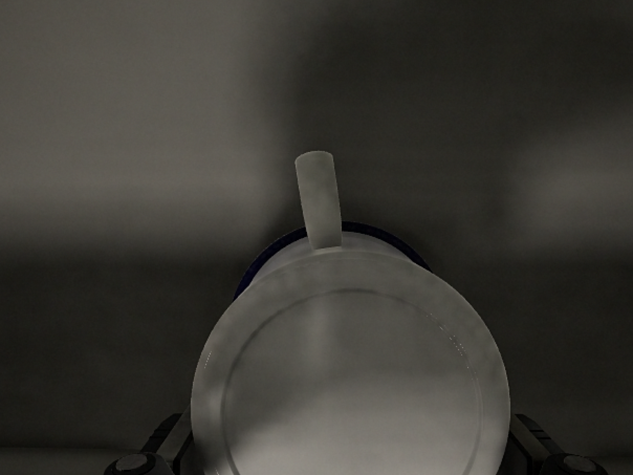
Determine the distance from the spot at [452, 93] to the white cup at [400, 364]. Tell me briefly.

Approximately 0.138 metres.

checking depth order, the spot at [235, 4] or the white cup at [400, 364] nearer the camera? Tell me briefly.

Looks like the white cup at [400, 364].

The spot at [39, 452] from the spot at [562, 441], distance? Tell me briefly.

Best guess: 0.249 metres.

how much behind the spot at [438, 408] is the spot at [621, 419]
Tell me briefly.

By about 0.099 metres.

I want to know how far the spot at [452, 93] is from the camera. Tell me briefly.

I'd estimate 0.200 metres.

camera to the spot at [472, 71] distance pls
Tell me briefly.

About 0.199 metres.

